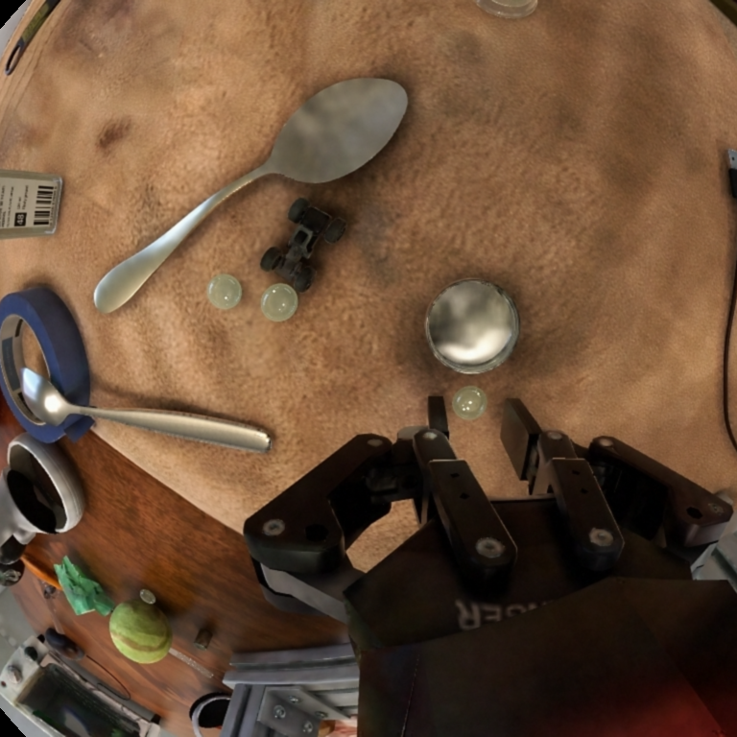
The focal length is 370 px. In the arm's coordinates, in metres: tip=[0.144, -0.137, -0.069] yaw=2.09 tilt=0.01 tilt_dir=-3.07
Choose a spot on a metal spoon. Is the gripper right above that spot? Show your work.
Metal spoon: pixel (300, 154)
Where the gripper would land: (470, 413)
Offset right in the picture ≈ -0.083 m
Offset up in the picture ≈ 0.118 m
Picture right, in the arm's axes = (cos(yaw), sin(yaw)) = (cos(2.09), sin(2.09)) = (-0.496, 0.868)
Picture up, in the arm's axes = (-sin(yaw), cos(yaw)) = (-0.868, -0.496)
Move = offset right * picture right + offset up * picture up = -0.083 * (-0.496, 0.868) + 0.118 * (-0.868, -0.496) = (-0.061, -0.131) m
New position = tip + move = (0.144, -0.137) + (-0.061, -0.131) = (0.083, -0.268) m
Distance to move = sqrt((-0.061)^2 + (-0.131)^2) = 0.145 m
Lined up (within 0.02 m)? 0.145 >= 0.02, so no
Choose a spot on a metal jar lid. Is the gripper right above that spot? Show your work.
Metal jar lid: pixel (479, 324)
Where the gripper would land: (470, 413)
Offset right in the picture ≈ 0.002 m
Offset up in the picture ≈ 0.042 m
Picture right, in the arm's axes = (cos(yaw), sin(yaw)) = (cos(2.09), sin(2.09)) = (-0.496, 0.868)
Picture up, in the arm's axes = (-sin(yaw), cos(yaw)) = (-0.868, -0.496)
Move = offset right * picture right + offset up * picture up = 0.002 * (-0.496, 0.868) + 0.042 * (-0.868, -0.496) = (-0.037, -0.019) m
New position = tip + move = (0.144, -0.137) + (-0.037, -0.019) = (0.107, -0.156) m
Distance to move = sqrt((-0.037)^2 + (-0.019)^2) = 0.042 m
Lined up (within 0.02 m)? 0.042 >= 0.02, so no
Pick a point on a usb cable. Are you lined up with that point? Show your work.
Usb cable: pixel (730, 155)
Where the gripper would land: (470, 413)
Offset right in the picture ≈ 0.153 m
Offset up in the picture ≈ 0.159 m
Picture right, in the arm's axes = (cos(yaw), sin(yaw)) = (cos(2.09), sin(2.09)) = (-0.496, 0.868)
Picture up, in the arm's axes = (-sin(yaw), cos(yaw)) = (-0.868, -0.496)
Move = offset right * picture right + offset up * picture up = 0.153 * (-0.496, 0.868) + 0.159 * (-0.868, -0.496) = (-0.214, 0.054) m
New position = tip + move = (0.144, -0.137) + (-0.214, 0.054) = (-0.070, -0.083) m
Distance to move = sqrt((-0.214)^2 + 0.054^2) = 0.221 m
Lined up (within 0.02 m)? 0.221 >= 0.02, so no
